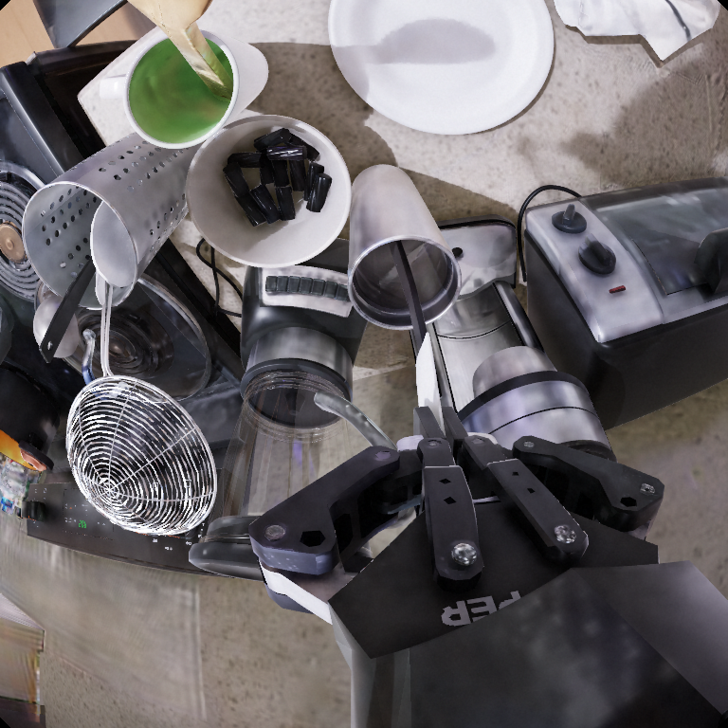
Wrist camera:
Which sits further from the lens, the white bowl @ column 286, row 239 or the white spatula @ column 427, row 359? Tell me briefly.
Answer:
The white bowl is the more distant one.
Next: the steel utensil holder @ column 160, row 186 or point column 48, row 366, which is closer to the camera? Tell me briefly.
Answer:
Pretty sure it's the steel utensil holder @ column 160, row 186.
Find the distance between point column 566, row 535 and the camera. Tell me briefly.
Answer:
I'd estimate 6.4 cm.
